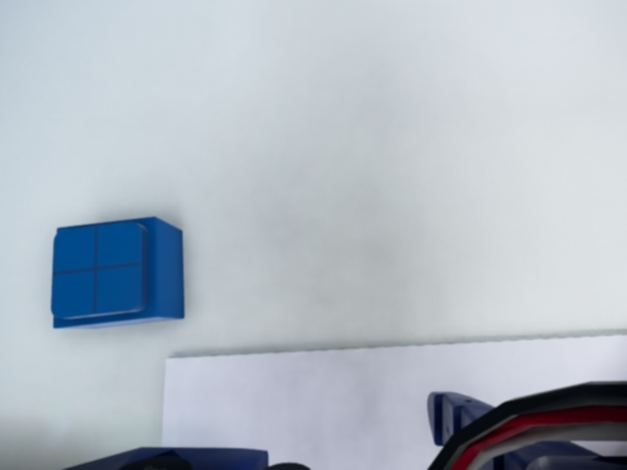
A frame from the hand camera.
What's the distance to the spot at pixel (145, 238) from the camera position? 135 mm
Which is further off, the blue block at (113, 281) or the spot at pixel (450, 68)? the spot at pixel (450, 68)
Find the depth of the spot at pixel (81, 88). 175 mm
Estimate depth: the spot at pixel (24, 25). 184 mm
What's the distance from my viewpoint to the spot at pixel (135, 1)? 181 mm
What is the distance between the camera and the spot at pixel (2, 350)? 157 mm
